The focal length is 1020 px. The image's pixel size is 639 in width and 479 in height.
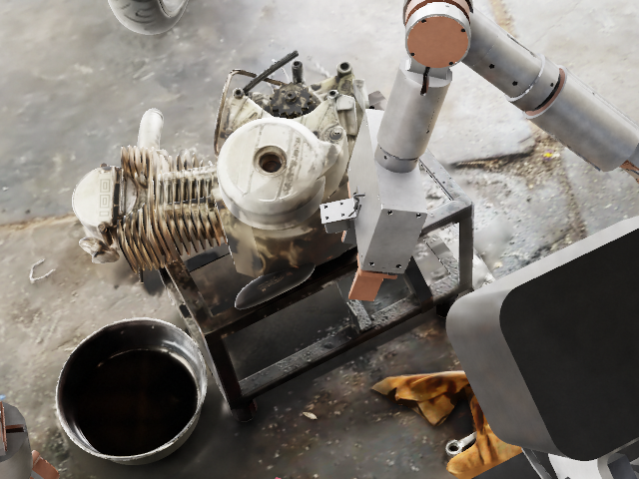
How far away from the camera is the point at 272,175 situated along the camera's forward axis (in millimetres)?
1195

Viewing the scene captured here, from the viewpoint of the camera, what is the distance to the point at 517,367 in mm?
369

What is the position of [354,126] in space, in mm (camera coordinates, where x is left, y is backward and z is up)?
(-45, -1281, 143)

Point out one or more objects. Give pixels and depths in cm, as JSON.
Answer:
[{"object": "motorcycle engine", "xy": [293, 177], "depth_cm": 118.5}, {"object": "black metal engine stand", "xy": [422, 297], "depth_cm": 149.5}]

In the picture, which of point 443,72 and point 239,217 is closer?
point 443,72

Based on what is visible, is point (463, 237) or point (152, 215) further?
point (463, 237)

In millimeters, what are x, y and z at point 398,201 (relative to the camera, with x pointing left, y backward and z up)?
(-72, -924, 35)

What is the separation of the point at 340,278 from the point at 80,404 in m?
0.46

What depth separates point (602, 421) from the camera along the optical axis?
1.218ft

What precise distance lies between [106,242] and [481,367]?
93.6 cm

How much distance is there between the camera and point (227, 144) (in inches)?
47.65

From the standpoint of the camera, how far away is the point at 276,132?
3.972ft

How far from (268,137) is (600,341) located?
86.4 cm

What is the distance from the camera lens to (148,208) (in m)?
1.28

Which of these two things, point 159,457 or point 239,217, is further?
point 159,457

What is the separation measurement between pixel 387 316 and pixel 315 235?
0.27 metres

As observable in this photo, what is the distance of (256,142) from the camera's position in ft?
3.96

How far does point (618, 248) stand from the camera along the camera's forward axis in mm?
380
